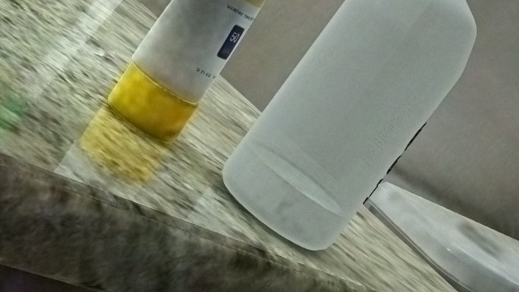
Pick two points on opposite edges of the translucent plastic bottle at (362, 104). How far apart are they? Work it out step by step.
Real span ~ 6.3 cm
Edge pixels: (301, 59), (412, 141)
Span in the image = sqrt((412 - 301)**2 + (141 - 59)**2) = 138 px
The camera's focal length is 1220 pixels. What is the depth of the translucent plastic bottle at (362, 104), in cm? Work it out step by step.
Depth = focal length * real span / span in the image = 1220 * 6.3 / 138 = 55.7 cm
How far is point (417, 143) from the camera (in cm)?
148.0
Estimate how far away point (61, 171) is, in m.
0.430
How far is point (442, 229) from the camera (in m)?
1.418
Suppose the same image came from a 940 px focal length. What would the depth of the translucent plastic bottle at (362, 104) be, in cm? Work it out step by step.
Depth = focal length * real span / span in the image = 940 * 6.3 / 138 = 42.9 cm
